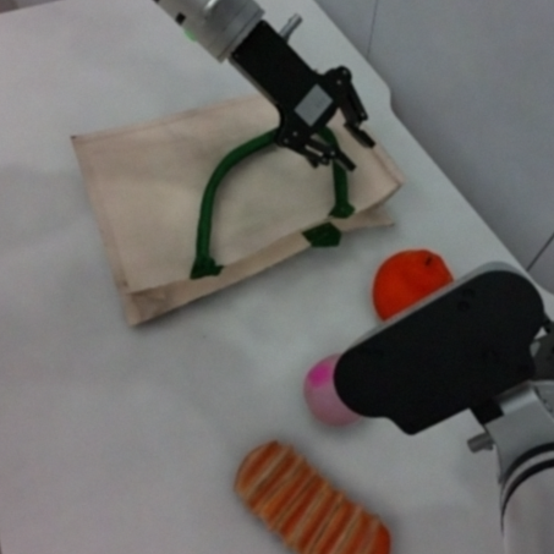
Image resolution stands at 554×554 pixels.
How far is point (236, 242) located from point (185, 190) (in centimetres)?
9.7

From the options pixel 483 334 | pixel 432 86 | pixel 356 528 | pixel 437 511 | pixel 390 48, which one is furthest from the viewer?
pixel 390 48

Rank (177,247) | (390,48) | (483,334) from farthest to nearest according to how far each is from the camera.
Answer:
(390,48)
(177,247)
(483,334)

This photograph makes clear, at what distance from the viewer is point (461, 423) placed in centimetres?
49.3

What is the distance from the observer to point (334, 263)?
585 mm

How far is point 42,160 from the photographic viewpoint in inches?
26.28

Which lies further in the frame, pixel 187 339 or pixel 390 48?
pixel 390 48

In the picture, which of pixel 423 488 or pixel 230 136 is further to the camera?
pixel 230 136

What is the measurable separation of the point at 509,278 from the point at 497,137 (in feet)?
1.433

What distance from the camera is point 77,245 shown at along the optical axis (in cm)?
60.4

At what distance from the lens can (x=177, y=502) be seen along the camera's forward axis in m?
0.468

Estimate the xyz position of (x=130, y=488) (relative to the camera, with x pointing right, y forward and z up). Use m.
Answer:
(-0.127, 0.475, -0.184)

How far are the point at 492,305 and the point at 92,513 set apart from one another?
404mm

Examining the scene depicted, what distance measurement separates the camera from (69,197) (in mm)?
638

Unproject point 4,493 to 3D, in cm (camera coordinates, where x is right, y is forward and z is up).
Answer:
(-23.3, 47.7, -18.5)

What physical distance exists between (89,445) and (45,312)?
0.498 ft

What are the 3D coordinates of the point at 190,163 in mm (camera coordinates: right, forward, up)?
(-98, 600, 131)

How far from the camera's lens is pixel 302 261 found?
23.14 inches

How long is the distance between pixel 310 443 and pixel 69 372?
24.4cm

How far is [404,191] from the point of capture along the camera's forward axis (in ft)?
2.087

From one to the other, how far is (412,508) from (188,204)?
1.218ft

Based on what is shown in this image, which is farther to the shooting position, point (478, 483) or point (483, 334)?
point (478, 483)

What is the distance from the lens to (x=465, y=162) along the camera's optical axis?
2.117 feet
